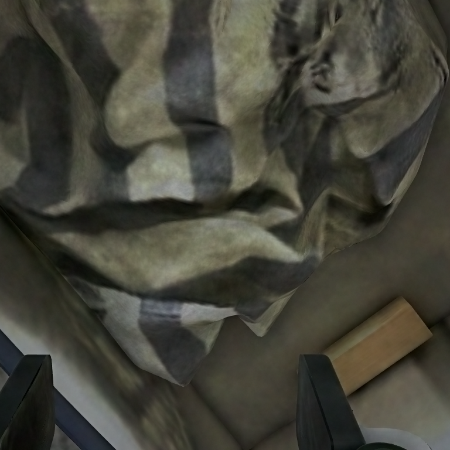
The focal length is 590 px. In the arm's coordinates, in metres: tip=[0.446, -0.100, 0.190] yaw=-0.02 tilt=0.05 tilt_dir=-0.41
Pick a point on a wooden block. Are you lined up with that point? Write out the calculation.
Wooden block: at (347, 357)
Going straight down, the gripper lands at: (174, 243)
Offset right in the image ≈ 0.097 m
Offset up in the image ≈ -0.084 m
Image right, in the arm's axes = (cos(yaw), sin(yaw)) = (cos(-0.02), sin(-0.02)) = (1.000, -0.020)
Image up, in the arm's axes = (-sin(yaw), cos(yaw)) = (0.020, 1.000)
Move = offset right × image right + offset up × image up = 0.097 × (1.000, -0.020) + (-0.084) × (0.020, 1.000) = (0.095, -0.086) m
Target = tip + move = (0.446, -0.100) + (0.095, -0.086) = (0.541, -0.186) m
Length of the move = √(0.095² + (-0.086)²) = 0.128 m
Lined up (within 0.02 m)? 0.128 ≥ 0.02, so no
